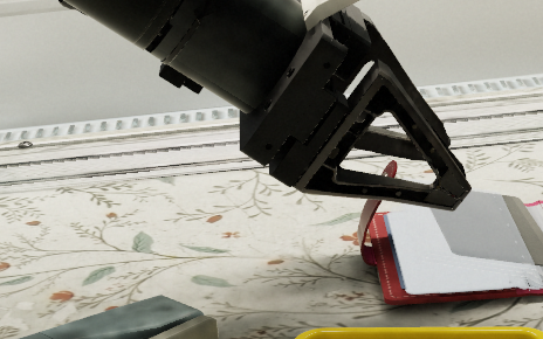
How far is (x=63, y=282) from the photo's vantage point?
2.283 ft

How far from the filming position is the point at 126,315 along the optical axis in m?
0.600

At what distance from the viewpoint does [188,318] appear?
596 mm

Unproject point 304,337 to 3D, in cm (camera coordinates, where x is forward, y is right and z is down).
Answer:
(52.7, 1.3, 6.4)

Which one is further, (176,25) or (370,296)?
(370,296)

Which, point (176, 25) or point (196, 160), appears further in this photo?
point (196, 160)

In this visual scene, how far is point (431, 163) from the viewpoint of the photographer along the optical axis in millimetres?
622

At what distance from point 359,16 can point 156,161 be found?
0.754ft

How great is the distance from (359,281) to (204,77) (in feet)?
0.418

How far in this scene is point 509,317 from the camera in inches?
24.27

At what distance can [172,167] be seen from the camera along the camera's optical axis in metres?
0.847

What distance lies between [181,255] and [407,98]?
16.9 centimetres

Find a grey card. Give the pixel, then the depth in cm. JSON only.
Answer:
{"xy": [538, 255], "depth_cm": 64.6}

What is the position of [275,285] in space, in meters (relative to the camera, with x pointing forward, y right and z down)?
(0.669, 0.002, 0.057)

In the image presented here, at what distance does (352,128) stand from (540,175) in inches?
7.48

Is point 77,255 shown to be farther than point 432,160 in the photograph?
Yes

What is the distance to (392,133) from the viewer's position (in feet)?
2.270

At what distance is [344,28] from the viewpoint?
2.037 ft
